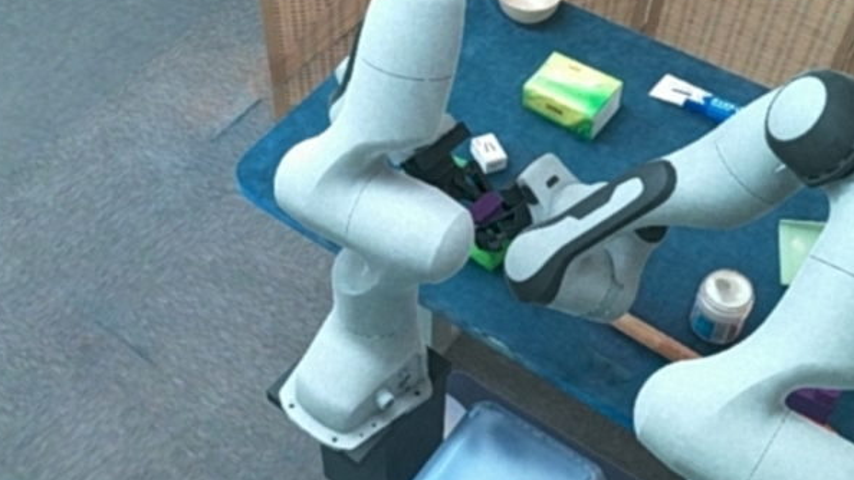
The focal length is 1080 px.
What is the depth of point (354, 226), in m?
1.234
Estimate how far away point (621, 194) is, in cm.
124.6
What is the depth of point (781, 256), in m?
1.627
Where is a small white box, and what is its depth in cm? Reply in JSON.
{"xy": [490, 150], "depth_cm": 176.4}
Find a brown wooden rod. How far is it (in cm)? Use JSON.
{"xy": [641, 329], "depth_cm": 153.2}
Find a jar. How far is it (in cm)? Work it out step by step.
Location: (715, 332)
Edge pixels: (691, 316), (738, 334)
Span in the image = sqrt((738 - 691)^2 + (334 - 316)^2) = 50 px
Physical span: about 6.7 cm
Distance = focal length * physical span / span in the image = 1080 * 6.7 / 50 = 144.7 cm
